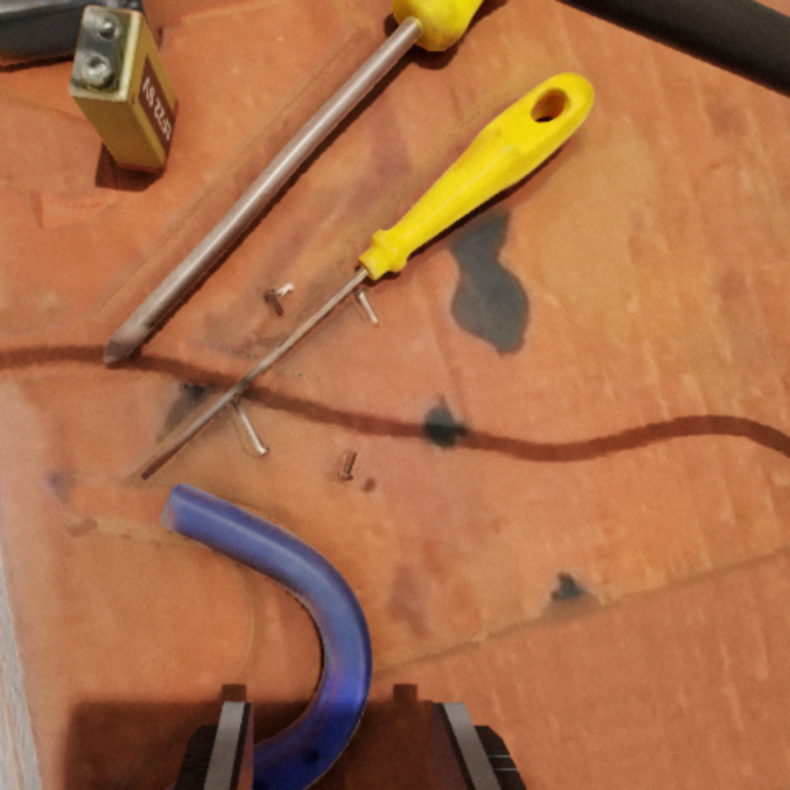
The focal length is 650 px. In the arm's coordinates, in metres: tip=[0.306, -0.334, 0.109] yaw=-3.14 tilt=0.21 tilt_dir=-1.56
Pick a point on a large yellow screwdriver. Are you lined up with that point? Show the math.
Large yellow screwdriver: at (430, 20)
Spot straight below the gripper: (338, 702)
Gap right in the picture ≈ 0.027 m
Gap up in the picture ≈ 0.200 m
Picture right, in the arm's axes = (cos(yaw), sin(yaw)) = (cos(-3.14), sin(-3.14)) = (-1.000, -0.002)
Picture up, in the arm's axes = (-sin(yaw), cos(yaw)) = (0.002, -1.000)
Move = gap right × picture right + gap up × picture up = 0.027 × (-1.000, -0.002) + 0.200 × (0.002, -1.000) = (-0.027, -0.200) m
Goal = tip + move = (0.306, -0.334) + (-0.027, -0.200) = (0.279, -0.534) m
Distance to move = √((-0.027)² + (-0.200)²) = 0.202 m
Lined up (within 0.02 m)? 0.202 ≥ 0.02, so no
